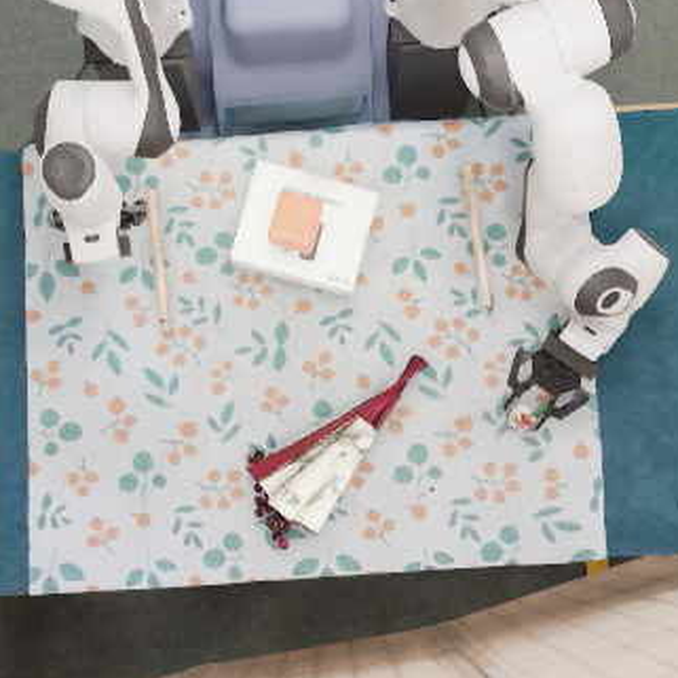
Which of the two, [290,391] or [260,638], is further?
[260,638]

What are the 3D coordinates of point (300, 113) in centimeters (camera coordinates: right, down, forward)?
(-6.9, -40.3, 253.9)

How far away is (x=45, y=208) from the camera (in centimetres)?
226.8

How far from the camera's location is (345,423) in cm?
219.0

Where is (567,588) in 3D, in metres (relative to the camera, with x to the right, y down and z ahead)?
(0.463, 0.507, 2.828)

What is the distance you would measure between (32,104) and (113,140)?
4.332ft

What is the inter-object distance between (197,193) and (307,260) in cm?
22.0

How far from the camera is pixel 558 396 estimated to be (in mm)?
2178

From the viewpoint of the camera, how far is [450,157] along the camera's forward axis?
2288 millimetres

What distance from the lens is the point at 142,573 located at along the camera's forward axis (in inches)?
86.14

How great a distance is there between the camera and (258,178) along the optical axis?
2.230m

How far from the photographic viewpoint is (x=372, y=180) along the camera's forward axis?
2281 mm

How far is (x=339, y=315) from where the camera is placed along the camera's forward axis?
88.56 inches

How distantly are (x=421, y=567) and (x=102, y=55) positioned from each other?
97.1 centimetres

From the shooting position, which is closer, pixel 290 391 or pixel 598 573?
pixel 290 391

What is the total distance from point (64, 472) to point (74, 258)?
1.474 ft

